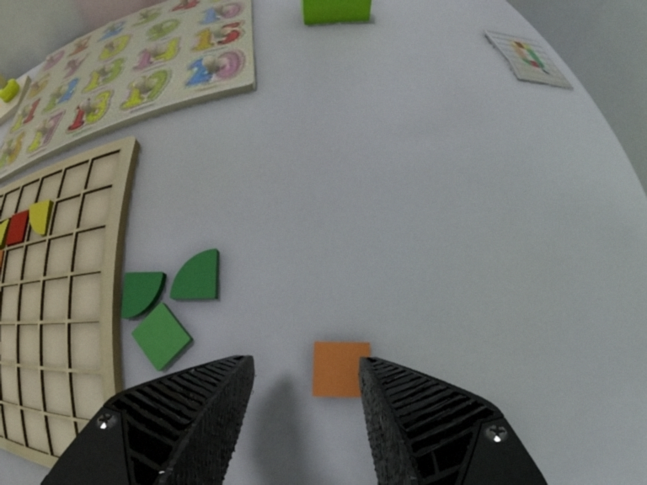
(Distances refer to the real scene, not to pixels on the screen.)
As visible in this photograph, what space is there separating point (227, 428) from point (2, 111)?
1.530 feet

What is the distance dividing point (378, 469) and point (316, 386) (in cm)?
7.1

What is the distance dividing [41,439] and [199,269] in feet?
0.56

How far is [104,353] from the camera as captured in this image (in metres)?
0.13

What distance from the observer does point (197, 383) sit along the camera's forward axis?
0.240ft

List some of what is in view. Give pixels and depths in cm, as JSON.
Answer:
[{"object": "wooden number puzzle board", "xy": [181, 45], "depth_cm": 20.7}, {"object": "small picture card", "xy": [524, 50], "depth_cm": 23.6}]

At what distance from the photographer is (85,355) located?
0.438 ft

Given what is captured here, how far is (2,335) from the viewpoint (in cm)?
13.2

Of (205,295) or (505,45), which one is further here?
(505,45)

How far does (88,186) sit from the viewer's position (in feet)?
0.57

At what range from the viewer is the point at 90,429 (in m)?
0.04

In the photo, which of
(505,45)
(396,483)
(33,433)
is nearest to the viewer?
(396,483)

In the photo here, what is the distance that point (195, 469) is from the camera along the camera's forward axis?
0.05 m

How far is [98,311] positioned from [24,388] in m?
0.10

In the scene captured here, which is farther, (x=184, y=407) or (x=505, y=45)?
(x=505, y=45)

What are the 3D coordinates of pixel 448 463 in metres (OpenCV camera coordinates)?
(0.026, 0.047, 0.050)

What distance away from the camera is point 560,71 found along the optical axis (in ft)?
0.75

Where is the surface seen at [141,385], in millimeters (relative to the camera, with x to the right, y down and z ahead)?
(-49, 39, 67)
